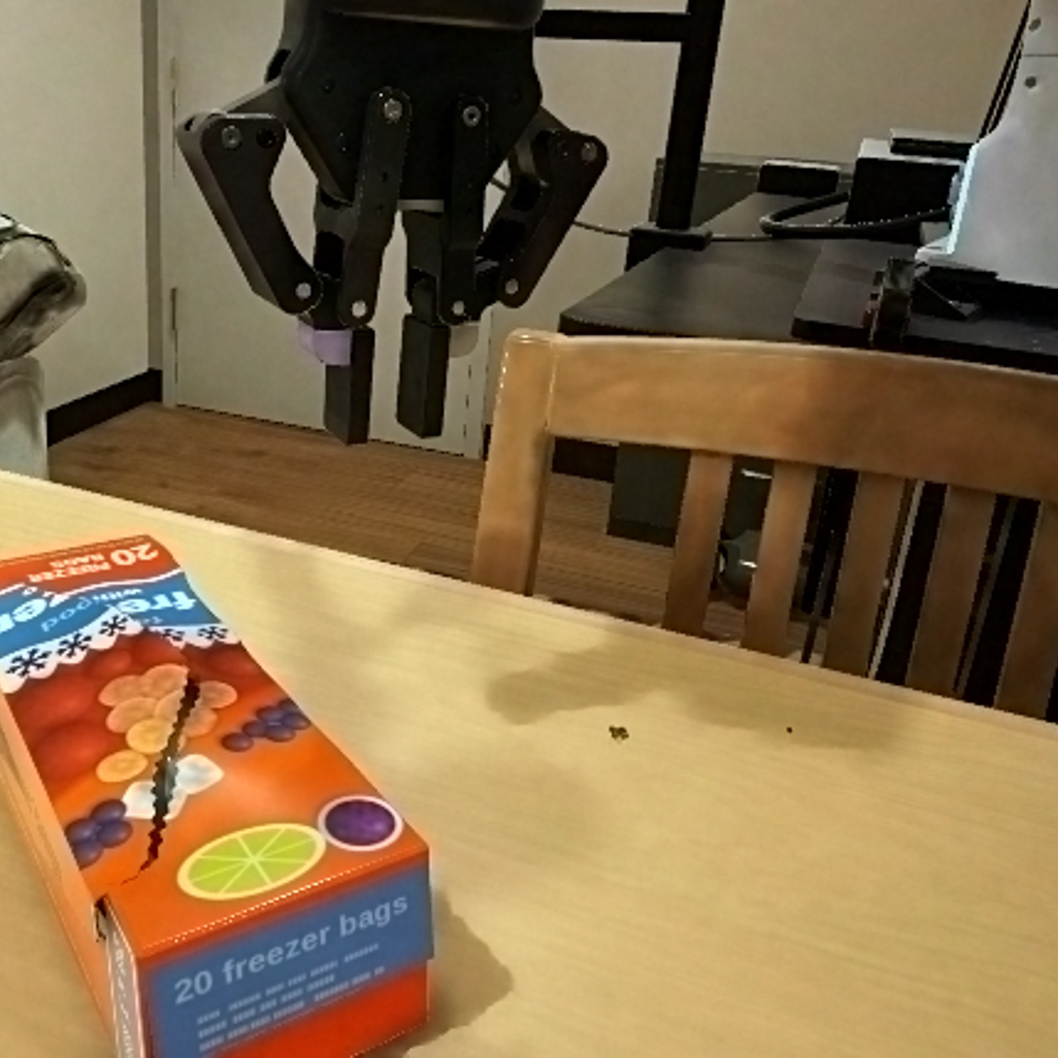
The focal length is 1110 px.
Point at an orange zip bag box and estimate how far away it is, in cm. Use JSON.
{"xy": [262, 815], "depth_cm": 28.3}
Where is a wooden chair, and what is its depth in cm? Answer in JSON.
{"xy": [627, 388], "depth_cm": 61.8}
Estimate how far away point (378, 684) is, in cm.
45.2
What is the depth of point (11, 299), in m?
2.03
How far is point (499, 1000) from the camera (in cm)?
30.3
